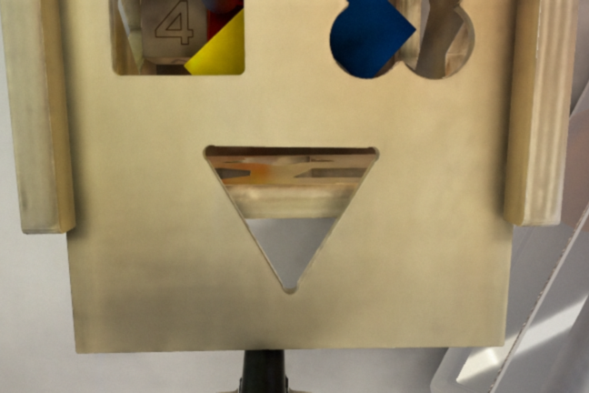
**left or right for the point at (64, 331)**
Left.

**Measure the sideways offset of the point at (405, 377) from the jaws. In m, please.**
Right 0.082 m.

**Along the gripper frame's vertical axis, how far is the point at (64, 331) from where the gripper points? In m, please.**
Down 0.043 m.

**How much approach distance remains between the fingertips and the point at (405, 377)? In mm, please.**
120 mm.

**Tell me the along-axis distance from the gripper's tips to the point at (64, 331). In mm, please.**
116 mm.

